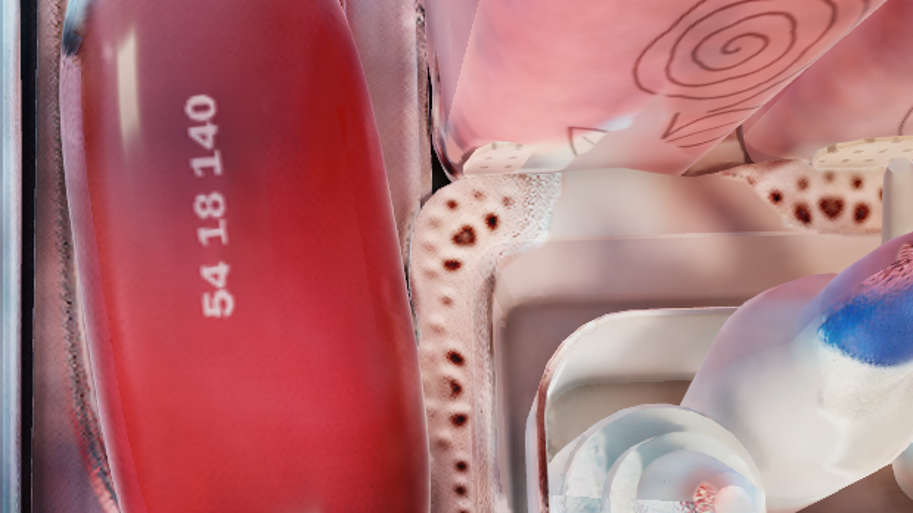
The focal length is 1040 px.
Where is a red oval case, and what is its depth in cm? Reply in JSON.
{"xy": [272, 142], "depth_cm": 21.0}
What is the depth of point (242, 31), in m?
0.21
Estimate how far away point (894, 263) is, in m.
0.13
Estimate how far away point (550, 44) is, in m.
0.18
